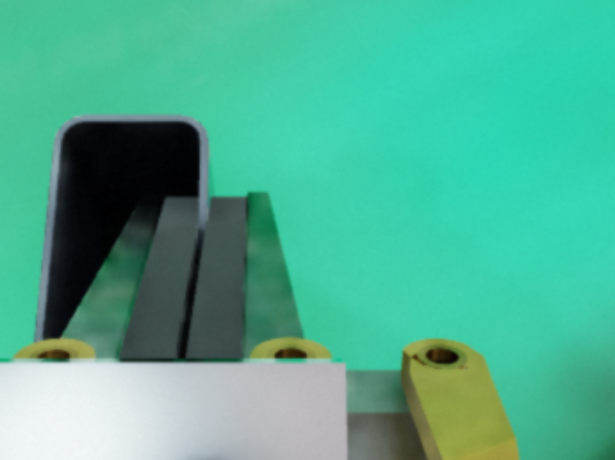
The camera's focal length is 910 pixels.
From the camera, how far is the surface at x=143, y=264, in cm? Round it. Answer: roughly 15 cm
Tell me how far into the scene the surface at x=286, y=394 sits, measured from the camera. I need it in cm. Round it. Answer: roughly 3 cm
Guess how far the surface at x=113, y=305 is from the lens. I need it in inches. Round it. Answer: roughly 5 in
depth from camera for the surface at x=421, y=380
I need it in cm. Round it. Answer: roughly 11 cm
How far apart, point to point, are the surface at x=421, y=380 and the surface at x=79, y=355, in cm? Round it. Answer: roughly 4 cm
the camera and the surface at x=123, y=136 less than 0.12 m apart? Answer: no
